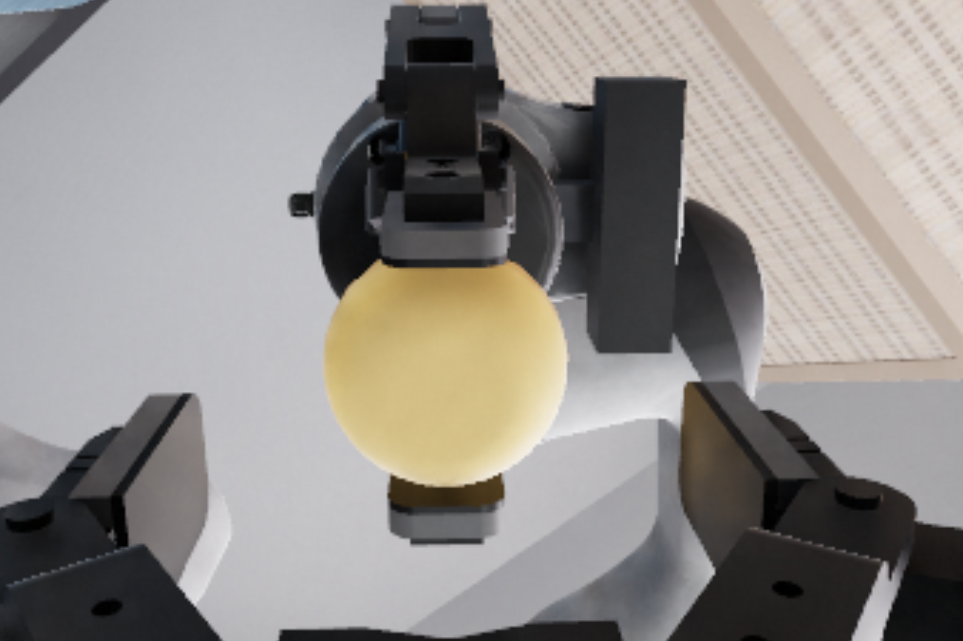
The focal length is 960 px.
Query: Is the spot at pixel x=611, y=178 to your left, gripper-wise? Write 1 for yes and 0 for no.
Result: 0
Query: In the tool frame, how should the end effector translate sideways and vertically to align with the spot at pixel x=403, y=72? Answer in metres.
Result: 0.008 m left, then 0.055 m up.
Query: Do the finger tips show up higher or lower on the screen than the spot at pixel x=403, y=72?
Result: Lower.
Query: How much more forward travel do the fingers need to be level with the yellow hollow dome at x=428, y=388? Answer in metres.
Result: Approximately 0.013 m.
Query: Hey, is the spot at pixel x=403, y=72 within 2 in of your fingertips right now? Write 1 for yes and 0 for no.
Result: 0
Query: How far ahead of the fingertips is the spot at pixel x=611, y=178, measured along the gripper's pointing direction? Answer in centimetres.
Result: Approximately 16.4 cm.
